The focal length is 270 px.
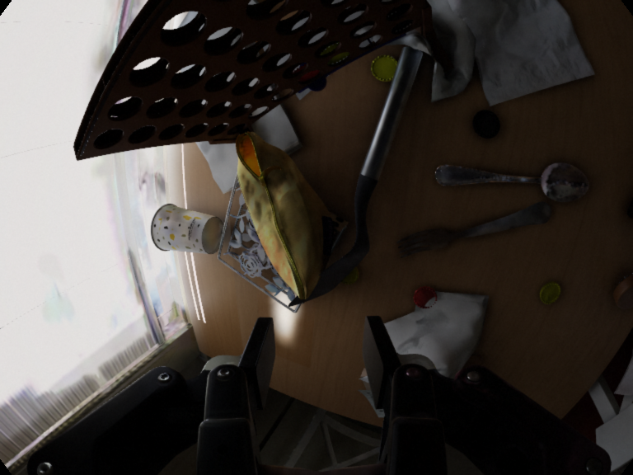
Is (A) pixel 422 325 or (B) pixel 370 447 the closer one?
(A) pixel 422 325

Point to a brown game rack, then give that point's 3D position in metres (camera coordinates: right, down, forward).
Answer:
[156, 118], at (-0.121, -0.090, 0.162)

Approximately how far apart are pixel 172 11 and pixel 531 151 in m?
0.34

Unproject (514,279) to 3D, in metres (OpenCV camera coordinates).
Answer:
(0.254, 0.054, 0.273)

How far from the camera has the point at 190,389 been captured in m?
0.07

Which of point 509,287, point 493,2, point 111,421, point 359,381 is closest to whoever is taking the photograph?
point 111,421

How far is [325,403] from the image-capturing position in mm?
497

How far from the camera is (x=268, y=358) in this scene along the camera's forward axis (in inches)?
3.81

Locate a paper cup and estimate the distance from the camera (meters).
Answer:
(172,223), 0.386 meters

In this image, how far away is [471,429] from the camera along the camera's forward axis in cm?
6.2

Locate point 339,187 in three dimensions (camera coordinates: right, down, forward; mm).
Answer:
(29, -63, 329)

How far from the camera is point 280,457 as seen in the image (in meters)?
0.88

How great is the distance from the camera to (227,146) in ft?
1.22

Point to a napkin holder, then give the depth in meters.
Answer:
[272, 287], 0.384 meters

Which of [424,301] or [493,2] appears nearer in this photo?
[493,2]

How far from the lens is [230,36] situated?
0.13 m

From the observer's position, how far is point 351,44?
0.623 feet

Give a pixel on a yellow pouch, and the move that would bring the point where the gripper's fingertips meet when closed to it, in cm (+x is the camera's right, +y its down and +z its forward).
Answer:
[308,229], offset (-0.9, -5.2, 16.3)

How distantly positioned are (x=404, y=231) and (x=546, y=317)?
0.25 metres

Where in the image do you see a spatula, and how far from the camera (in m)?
[386,137], 0.256 m

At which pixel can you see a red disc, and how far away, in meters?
(427, 293), 0.324 meters

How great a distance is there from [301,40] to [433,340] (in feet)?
1.21

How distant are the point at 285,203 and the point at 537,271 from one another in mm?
328
